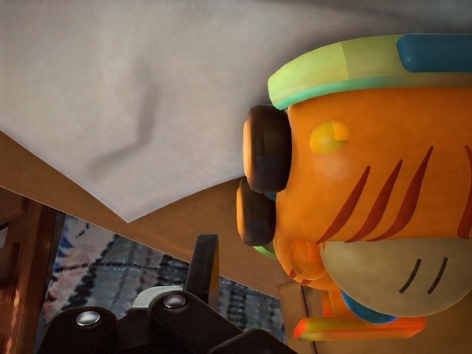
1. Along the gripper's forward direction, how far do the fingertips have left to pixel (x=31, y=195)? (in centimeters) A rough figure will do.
It's 4 cm.
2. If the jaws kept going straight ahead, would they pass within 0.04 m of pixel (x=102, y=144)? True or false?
false
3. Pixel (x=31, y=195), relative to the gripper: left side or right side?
Left, that's it.
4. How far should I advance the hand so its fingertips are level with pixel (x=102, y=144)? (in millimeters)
Approximately 9 mm.
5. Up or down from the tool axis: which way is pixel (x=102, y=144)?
Move the gripper up.
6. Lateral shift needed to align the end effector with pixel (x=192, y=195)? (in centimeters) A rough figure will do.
6 cm to the left, more or less.
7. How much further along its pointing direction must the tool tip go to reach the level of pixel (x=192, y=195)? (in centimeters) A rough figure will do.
5 cm ahead.
